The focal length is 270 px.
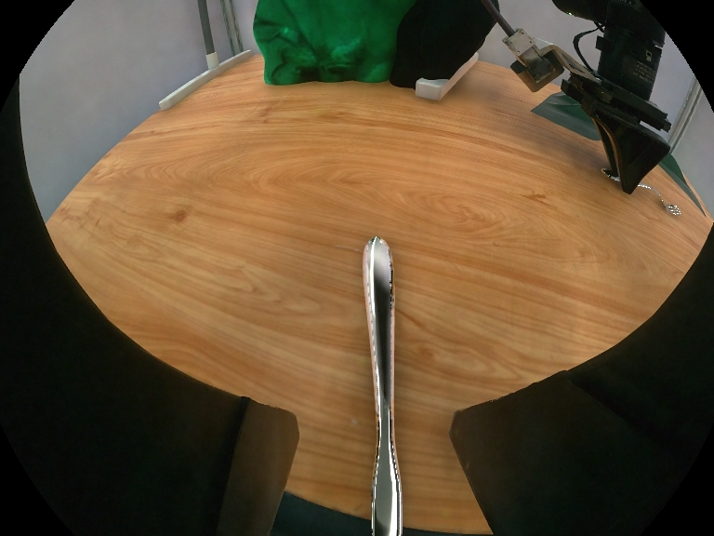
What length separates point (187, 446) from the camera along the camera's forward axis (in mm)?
25

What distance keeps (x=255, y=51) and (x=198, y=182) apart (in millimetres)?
647

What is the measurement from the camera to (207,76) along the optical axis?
0.399 m

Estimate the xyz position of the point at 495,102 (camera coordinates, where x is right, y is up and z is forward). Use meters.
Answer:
(0.177, 0.210, 0.264)

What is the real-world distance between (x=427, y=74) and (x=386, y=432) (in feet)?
1.076

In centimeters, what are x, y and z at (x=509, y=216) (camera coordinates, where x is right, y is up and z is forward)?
(9.8, 3.3, 15.1)

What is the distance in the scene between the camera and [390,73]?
27.8 centimetres

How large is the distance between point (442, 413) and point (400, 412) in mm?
18

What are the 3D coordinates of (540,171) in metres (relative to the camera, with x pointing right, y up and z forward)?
(0.156, 0.082, 0.180)

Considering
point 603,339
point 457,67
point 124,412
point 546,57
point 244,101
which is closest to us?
point 124,412

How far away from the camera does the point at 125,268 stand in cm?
14.2

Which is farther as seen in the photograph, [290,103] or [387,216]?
[290,103]

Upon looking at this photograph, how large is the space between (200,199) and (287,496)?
19.6 cm

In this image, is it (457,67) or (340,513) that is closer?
(340,513)

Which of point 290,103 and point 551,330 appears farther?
point 290,103

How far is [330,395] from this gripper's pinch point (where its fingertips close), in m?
0.033

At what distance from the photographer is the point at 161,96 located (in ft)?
1.277

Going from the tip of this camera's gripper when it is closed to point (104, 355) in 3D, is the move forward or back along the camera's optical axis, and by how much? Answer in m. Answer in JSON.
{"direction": "back", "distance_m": 0.058}

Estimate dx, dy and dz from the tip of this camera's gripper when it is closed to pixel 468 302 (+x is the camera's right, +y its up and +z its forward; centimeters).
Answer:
(4.7, 2.6, 4.7)

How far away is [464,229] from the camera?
0.146m

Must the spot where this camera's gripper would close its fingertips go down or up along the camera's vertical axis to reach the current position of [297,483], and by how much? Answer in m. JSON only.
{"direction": "down", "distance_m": 0.041}

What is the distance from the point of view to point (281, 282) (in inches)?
5.16

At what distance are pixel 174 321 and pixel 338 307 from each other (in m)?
0.091

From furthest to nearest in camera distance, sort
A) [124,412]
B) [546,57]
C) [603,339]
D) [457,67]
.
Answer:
[457,67] > [546,57] > [603,339] > [124,412]

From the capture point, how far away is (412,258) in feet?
0.446

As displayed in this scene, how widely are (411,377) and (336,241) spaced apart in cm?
8.0

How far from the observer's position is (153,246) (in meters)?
0.152
